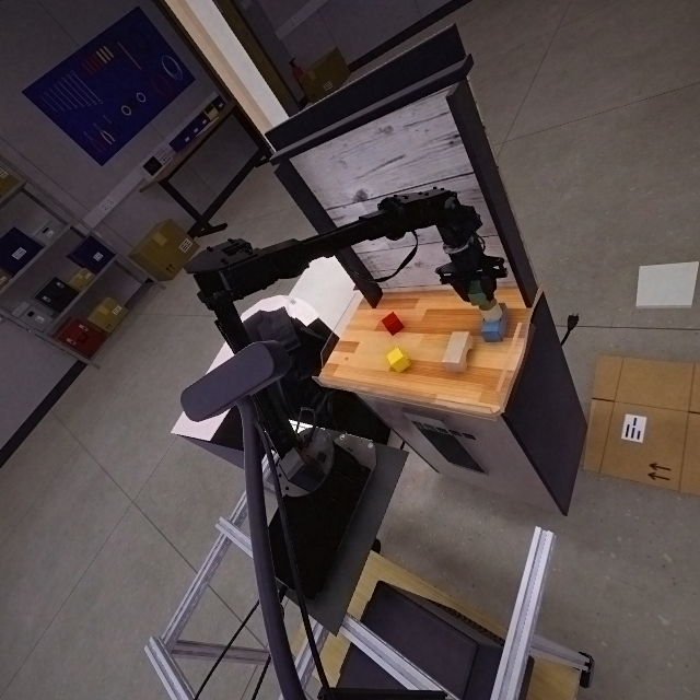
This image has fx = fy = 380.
Camera-wise, the blue block at (488,329) or the dark rectangular panel at (466,461), which is closer?
Answer: The blue block is closer to the camera.
please estimate depth for the natural wood arch block at (455,362)
Use cm. A rough figure will do.
Answer: Estimated at 60 cm.
the depth at the surface at (350,697) in cm? A rough figure will do.
Answer: The camera is 28 cm from the surface at (350,697).
Is the surface at (482,643) set back farther from the camera than the surface at (451,384)? (Y/N)
Answer: N
How long would a straight line from the dark rectangular panel at (466,461) to the natural wood arch block at (455,362) be in cm? A rough figure will do.
Answer: I'd say 33 cm.
Tell me the distance from the viewpoint to the surface at (415,610). Use cm. A rough figure will do.
Answer: I'd estimate 51 cm.
The surface at (356,500) further away than the surface at (535,584)? (Y/N)
Answer: Y
